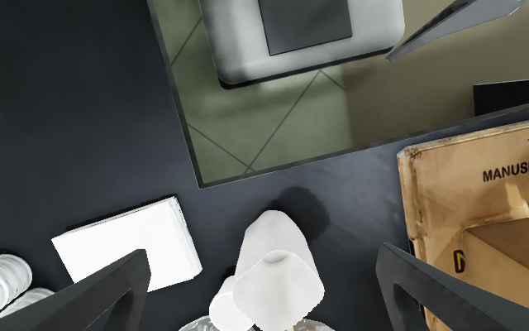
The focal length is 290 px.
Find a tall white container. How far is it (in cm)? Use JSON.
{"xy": [272, 263], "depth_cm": 35.1}
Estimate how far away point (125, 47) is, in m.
0.30
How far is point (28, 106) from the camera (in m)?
0.31
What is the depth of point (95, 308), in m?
0.08
